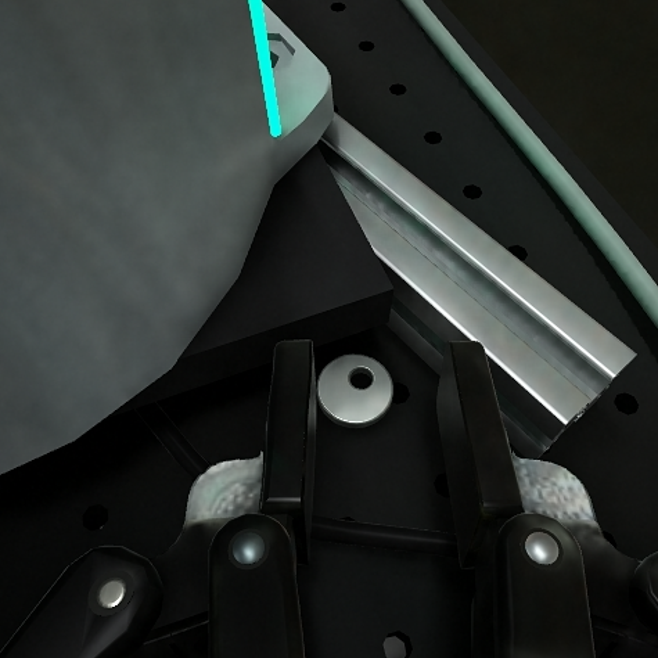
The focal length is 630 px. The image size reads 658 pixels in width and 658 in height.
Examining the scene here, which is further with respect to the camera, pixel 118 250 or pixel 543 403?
pixel 543 403

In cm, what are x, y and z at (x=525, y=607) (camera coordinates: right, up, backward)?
(2.6, -3.7, -8.4)

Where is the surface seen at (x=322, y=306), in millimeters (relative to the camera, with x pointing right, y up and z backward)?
(-1, 5, -132)

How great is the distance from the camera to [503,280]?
0.144m

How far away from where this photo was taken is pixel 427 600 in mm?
135

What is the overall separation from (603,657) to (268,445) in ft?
0.196

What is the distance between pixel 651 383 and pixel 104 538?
0.449 feet

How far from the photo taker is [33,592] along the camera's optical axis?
0.136 meters

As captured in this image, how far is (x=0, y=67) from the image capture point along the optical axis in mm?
78

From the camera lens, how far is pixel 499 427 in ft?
0.353

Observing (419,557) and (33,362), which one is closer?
(33,362)

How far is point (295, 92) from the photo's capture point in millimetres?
152

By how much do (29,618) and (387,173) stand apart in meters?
0.122

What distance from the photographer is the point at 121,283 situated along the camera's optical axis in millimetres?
108

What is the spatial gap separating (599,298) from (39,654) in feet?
0.498

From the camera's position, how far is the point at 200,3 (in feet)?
0.338

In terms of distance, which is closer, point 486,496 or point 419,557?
point 486,496
